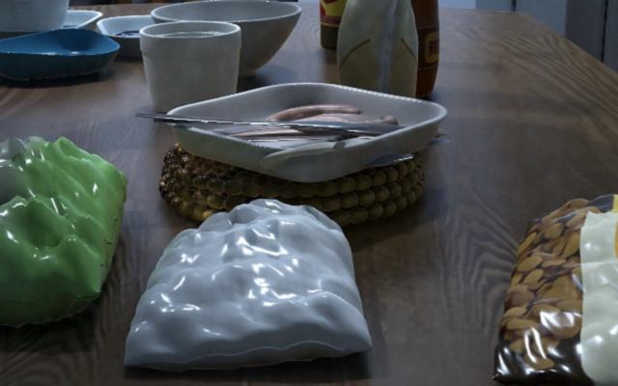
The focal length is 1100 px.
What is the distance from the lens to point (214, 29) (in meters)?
0.961

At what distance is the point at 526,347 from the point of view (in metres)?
0.451

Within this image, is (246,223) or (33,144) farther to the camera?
(33,144)

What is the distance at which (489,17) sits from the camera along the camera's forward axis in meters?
1.382

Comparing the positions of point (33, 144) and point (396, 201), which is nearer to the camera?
point (33, 144)

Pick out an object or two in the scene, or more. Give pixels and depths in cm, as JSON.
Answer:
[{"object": "white packet", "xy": [209, 301], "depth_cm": 48.2}, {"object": "blue square dish", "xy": [86, 45], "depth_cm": 114.3}, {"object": "white tray", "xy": [378, 134], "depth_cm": 66.9}]

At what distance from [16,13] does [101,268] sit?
755 mm

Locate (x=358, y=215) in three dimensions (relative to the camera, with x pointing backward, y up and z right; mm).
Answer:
(-642, -13, 29)

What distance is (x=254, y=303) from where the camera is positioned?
47.7 cm

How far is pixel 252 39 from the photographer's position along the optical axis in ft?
3.304

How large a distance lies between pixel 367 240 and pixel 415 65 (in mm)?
259

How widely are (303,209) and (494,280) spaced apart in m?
0.105

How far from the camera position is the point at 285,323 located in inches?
18.38

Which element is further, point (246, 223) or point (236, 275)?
point (246, 223)

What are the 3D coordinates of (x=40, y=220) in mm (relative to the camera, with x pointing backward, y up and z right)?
(-520, -13, -127)

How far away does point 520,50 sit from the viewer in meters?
1.167

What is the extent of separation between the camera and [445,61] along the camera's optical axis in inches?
44.00

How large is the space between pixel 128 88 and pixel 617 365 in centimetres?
67.4
